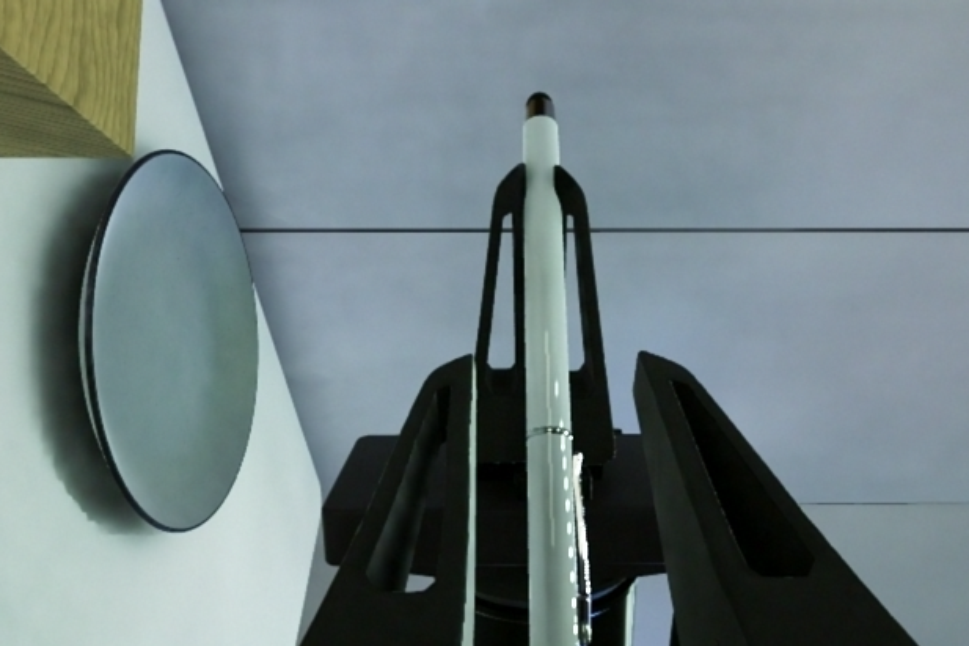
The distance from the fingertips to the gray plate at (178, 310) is 0.394 m.
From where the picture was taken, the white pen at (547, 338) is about 0.150 m away.
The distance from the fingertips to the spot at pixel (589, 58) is 0.409 m.
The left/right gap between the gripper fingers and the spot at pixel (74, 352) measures 0.219 m to the left.
